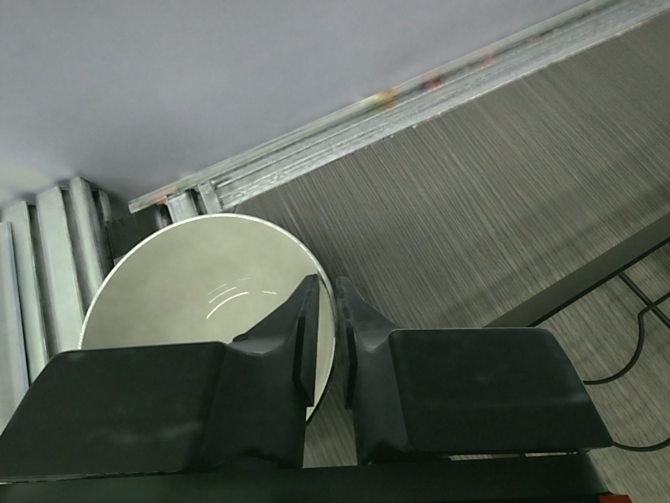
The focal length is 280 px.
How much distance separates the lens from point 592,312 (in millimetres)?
182

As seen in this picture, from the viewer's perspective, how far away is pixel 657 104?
0.739ft

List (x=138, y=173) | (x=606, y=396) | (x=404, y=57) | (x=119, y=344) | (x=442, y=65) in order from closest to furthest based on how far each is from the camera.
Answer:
(x=119, y=344), (x=606, y=396), (x=138, y=173), (x=404, y=57), (x=442, y=65)

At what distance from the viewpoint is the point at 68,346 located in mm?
200

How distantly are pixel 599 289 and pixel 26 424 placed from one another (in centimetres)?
25.7

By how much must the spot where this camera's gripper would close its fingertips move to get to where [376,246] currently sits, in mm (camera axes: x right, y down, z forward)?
(35, -14, 62)

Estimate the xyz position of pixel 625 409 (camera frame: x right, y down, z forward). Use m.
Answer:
(0.168, 0.091, 0.165)

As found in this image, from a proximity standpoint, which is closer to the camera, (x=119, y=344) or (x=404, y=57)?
(x=119, y=344)

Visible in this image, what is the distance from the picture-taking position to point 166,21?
180mm

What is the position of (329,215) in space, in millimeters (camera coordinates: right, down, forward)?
(-4, -27, 215)

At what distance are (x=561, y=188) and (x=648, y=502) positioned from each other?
188 mm

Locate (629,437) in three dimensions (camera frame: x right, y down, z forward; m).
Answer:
(0.166, 0.105, 0.161)

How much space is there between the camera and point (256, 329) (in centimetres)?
8.3

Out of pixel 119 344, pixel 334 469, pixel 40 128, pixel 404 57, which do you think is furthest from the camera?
pixel 404 57

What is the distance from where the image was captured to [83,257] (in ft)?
0.753

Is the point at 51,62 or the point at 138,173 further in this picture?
the point at 138,173

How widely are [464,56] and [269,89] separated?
0.225 metres

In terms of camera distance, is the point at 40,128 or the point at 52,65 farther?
the point at 40,128

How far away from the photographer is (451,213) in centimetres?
20.9

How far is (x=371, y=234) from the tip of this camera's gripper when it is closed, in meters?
0.076

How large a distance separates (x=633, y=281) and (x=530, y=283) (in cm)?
6.5

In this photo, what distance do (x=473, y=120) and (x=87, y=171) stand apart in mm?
327

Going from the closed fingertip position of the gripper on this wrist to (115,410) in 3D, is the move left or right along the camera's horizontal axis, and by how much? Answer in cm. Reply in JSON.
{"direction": "left", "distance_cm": 1.8}

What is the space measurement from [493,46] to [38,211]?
0.475 m

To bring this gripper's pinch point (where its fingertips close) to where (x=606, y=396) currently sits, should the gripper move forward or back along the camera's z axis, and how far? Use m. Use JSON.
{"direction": "forward", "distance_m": 0.024}

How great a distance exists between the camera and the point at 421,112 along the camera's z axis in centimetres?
27.1

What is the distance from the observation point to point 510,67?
0.277 metres
